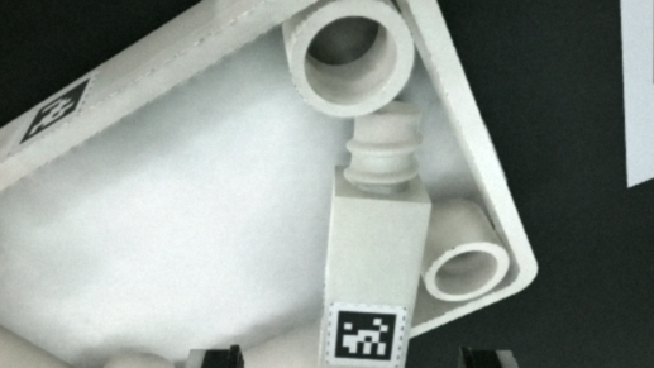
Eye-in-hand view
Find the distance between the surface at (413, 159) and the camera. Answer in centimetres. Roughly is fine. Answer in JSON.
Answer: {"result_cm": 16}
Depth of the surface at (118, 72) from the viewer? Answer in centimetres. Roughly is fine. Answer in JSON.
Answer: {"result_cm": 14}
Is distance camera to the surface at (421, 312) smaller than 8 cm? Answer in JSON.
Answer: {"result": false}
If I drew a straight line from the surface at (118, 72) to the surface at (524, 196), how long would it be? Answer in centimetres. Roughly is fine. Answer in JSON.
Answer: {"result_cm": 16}
